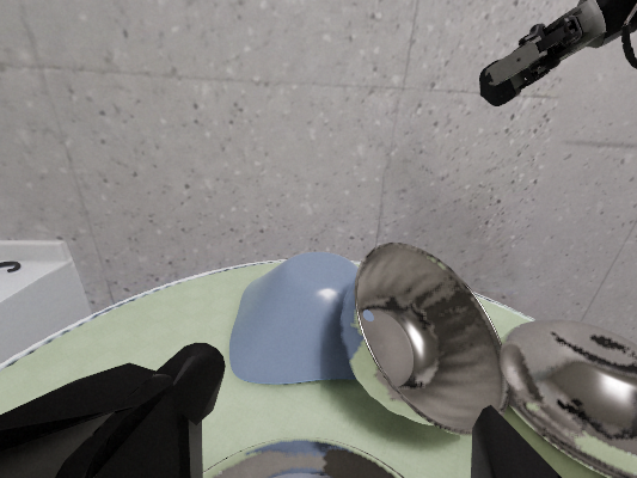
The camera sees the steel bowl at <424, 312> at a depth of 27cm.
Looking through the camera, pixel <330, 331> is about 25cm away.
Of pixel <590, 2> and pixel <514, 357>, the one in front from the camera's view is pixel <514, 357>.
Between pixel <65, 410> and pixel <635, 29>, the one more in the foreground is pixel <65, 410>.
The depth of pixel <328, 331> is 25cm.
